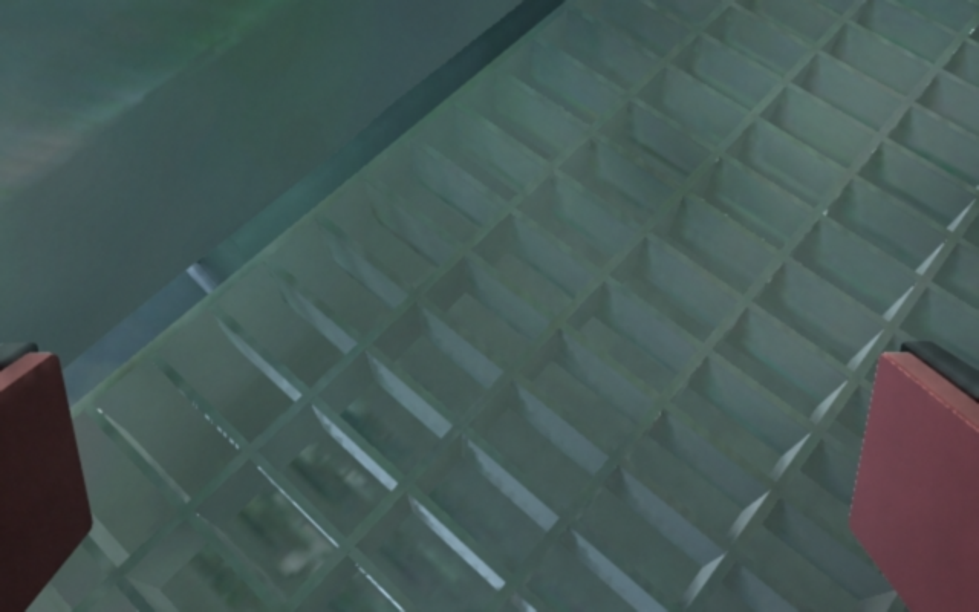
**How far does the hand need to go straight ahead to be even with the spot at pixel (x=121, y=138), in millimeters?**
191 mm.

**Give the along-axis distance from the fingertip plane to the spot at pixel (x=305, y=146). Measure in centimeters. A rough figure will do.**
27 cm.

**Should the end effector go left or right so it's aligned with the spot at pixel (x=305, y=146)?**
Left.

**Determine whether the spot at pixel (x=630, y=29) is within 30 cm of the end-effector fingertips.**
No.

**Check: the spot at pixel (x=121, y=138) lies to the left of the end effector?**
Yes.

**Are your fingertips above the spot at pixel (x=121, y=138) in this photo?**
No.

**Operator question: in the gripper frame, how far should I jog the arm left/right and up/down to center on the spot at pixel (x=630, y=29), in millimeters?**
Right: 86 mm, up: 49 mm.

